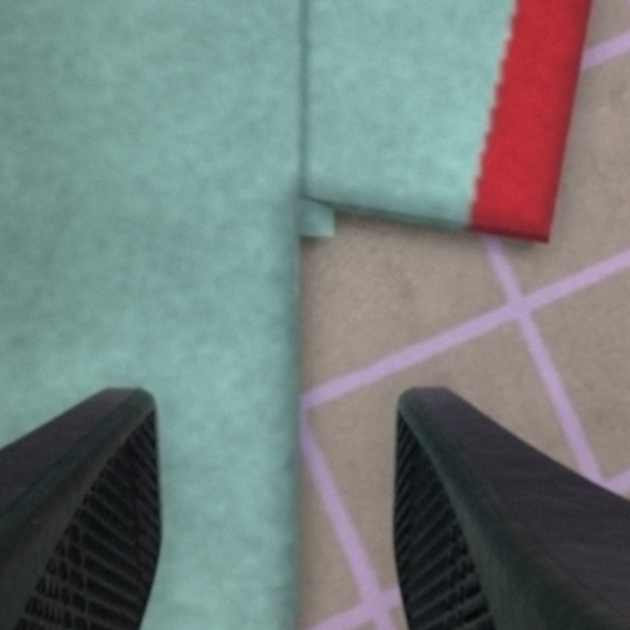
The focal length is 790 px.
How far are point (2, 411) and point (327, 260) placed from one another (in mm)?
62

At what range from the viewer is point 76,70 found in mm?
135

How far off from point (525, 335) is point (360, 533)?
0.158ft

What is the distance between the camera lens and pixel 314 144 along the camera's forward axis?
141 mm

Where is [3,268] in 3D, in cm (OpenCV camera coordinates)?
(-5.3, -0.8, 13.4)

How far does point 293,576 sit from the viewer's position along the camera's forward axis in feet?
0.460

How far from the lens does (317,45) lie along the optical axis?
0.464ft

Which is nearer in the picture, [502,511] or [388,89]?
[502,511]

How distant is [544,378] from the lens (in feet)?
0.500

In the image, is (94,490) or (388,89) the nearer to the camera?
(94,490)

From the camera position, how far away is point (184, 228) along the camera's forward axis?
0.138 metres

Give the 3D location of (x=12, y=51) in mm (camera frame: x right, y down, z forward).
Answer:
(-52, -45, 134)

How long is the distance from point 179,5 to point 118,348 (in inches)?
2.42

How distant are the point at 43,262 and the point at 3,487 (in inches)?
3.06

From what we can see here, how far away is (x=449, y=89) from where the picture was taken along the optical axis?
0.475ft

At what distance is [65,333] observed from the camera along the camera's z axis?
0.135 meters

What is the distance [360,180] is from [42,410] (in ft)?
0.224

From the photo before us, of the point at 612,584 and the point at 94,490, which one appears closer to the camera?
the point at 612,584

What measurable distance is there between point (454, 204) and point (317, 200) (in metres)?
0.025

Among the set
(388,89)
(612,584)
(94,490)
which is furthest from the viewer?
(388,89)

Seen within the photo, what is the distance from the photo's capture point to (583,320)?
0.154 meters

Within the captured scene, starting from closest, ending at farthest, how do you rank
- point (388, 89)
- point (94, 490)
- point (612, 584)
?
1. point (612, 584)
2. point (94, 490)
3. point (388, 89)

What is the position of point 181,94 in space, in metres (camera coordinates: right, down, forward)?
(-0.024, -0.039, 0.138)
